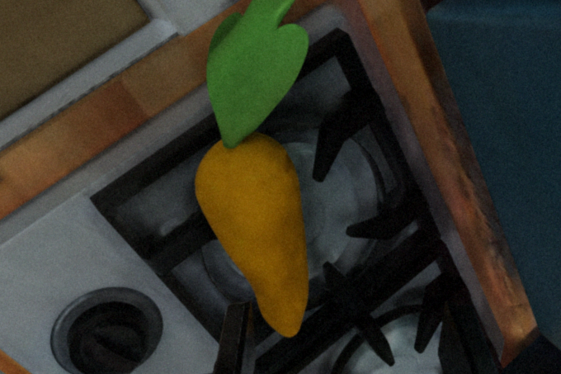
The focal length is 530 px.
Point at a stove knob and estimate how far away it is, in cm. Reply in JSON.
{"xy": [95, 338], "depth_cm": 23.0}
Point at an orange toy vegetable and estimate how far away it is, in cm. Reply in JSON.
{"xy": [243, 210], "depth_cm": 20.2}
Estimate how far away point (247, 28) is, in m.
0.199
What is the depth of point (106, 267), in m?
0.239
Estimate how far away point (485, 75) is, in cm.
21.5
